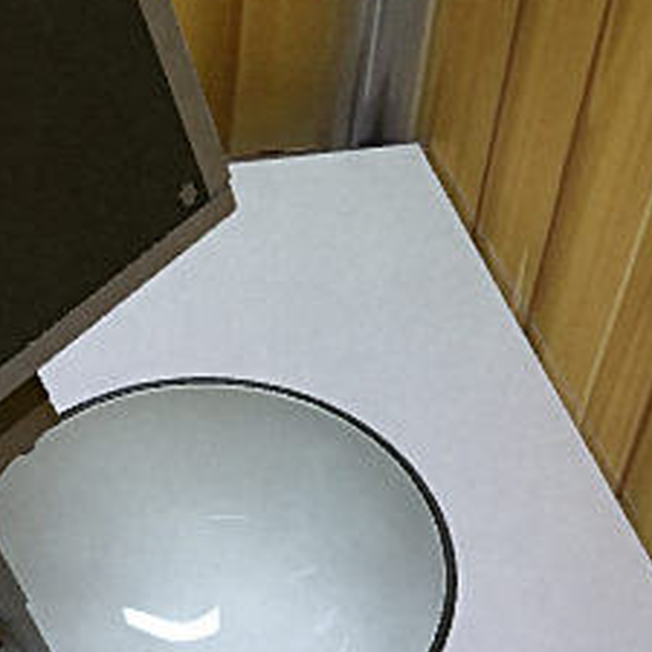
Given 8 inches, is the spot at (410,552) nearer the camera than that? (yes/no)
no

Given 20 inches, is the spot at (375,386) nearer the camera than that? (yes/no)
no

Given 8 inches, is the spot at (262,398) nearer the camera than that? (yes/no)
no

